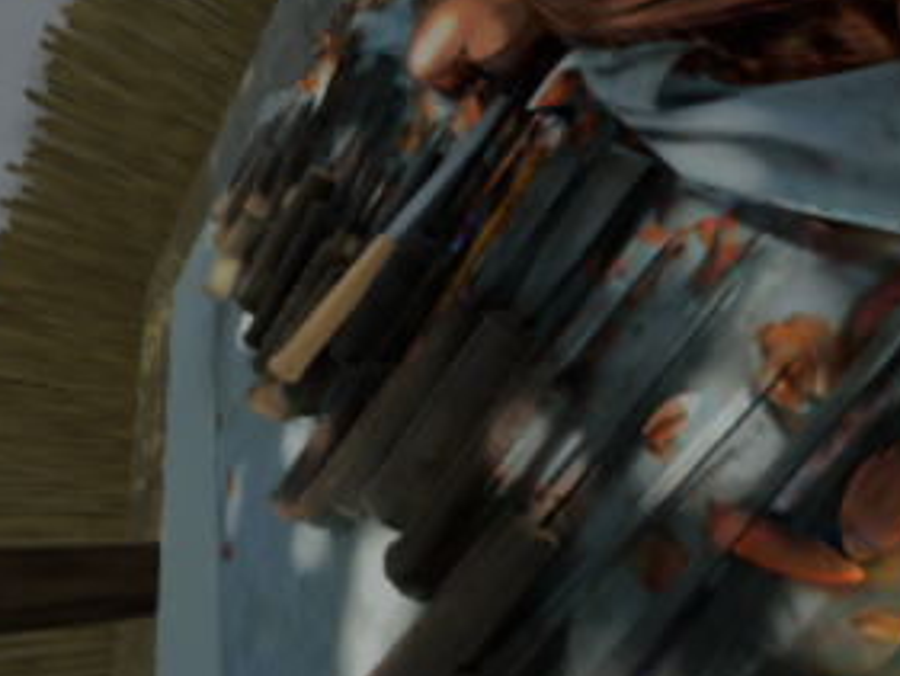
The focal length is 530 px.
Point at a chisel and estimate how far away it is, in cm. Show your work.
Pixel: (408, 469)
Endpoints: (376, 522), (640, 156)
Size in pixels = √((640 − 376)² + (522 − 156)²) = 451 px
Physical size ≈ 21.2 cm
Depth = focal length × physical size / size in pixels = 530 × 21.2 / 451 = 24.9 cm
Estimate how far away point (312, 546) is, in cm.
37.8
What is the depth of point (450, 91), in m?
0.346
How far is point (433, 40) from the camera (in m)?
0.345
